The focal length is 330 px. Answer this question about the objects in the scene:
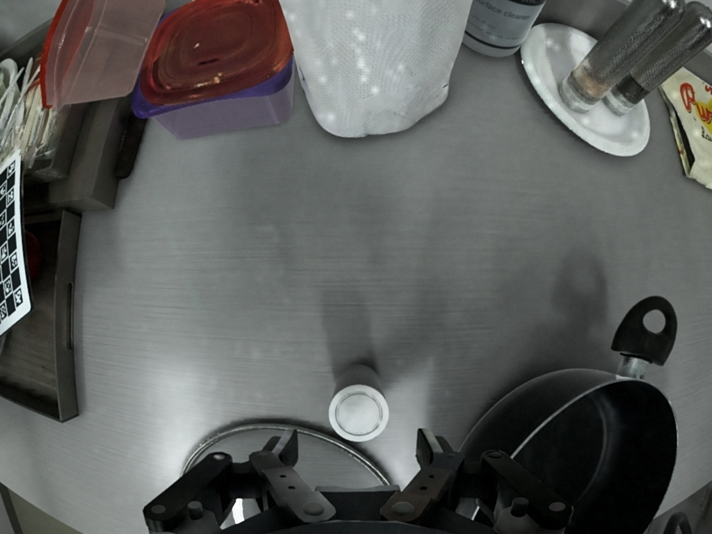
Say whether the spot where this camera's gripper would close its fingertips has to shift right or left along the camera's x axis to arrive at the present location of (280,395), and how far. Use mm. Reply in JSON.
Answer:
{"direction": "left", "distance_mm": 72}

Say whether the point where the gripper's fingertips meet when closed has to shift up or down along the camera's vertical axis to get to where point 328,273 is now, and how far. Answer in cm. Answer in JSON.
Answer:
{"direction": "up", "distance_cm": 9.3}

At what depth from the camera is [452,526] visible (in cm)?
7.5

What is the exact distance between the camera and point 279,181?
12.47 inches

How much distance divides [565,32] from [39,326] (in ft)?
2.732

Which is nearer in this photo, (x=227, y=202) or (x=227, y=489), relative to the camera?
(x=227, y=489)

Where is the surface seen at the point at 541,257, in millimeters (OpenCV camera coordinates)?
(192, -10, 308)

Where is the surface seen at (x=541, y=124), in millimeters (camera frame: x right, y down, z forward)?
(220, -169, 328)

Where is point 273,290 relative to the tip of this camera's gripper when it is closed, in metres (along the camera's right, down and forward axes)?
(-0.078, -0.077, 0.130)

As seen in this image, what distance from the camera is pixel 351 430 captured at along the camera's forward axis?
0.203m

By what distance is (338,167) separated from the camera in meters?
0.319

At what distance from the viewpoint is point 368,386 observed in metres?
0.209

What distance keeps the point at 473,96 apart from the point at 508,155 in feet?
0.263

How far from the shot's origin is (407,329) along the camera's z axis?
0.300 metres

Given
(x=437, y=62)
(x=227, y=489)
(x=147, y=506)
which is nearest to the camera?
(x=147, y=506)

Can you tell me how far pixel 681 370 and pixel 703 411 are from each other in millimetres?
126

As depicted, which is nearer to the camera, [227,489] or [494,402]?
[227,489]

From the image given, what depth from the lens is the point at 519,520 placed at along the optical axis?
0.075 metres

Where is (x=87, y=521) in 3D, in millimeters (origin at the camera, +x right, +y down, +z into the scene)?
(-381, 361, 261)

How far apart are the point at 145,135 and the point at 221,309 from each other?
23.7 centimetres

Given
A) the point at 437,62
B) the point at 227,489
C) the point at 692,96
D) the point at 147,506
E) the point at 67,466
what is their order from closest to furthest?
the point at 147,506 < the point at 227,489 < the point at 437,62 < the point at 67,466 < the point at 692,96

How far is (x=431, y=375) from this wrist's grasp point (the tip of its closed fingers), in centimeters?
13.9

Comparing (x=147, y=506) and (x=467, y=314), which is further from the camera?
(x=467, y=314)

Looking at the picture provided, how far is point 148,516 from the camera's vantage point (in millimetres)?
66

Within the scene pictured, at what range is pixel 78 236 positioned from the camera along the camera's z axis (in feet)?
1.009

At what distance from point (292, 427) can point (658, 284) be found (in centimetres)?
46.8

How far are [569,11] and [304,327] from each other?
549 mm
